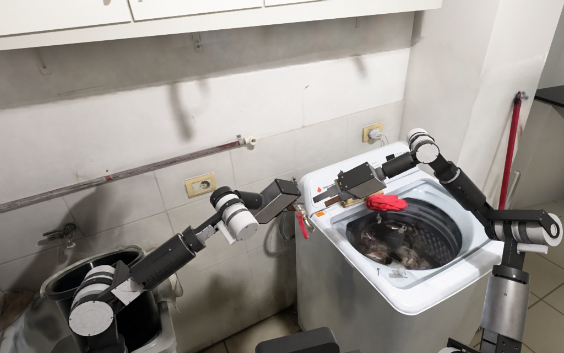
### Give the depth of the red broom handle at (511, 144) relative to the camera. (Unit: centimetres)
Approximately 143 centimeters.

### Depth of the spot at (371, 304) from the viewer? (Unit: centimetres)
Estimated at 100 centimeters.

### If I'm looking through this camera, how far away is the red cloth at (381, 199)? (Unit: centimetres)
123 centimeters.

### please estimate depth for the spot at (221, 128)
(Unit: centimetres)
Approximately 121 centimeters.

### what is distance of the gold socket at (364, 130) to the camera
(Unit: centimetres)
The camera is 154 centimeters from the gold socket at (364, 130).

### Can you estimate how far the gold socket at (364, 130) is from the spot at (371, 304)? (Unit: centimetres)
roughly 85 centimeters

### Need depth of the spot at (248, 164) from the camera. (Unit: centimetres)
The depth is 134 centimeters.

### Is the gap between the camera and the spot at (167, 144) smaller than 70 centimeters? Answer yes or no.
No

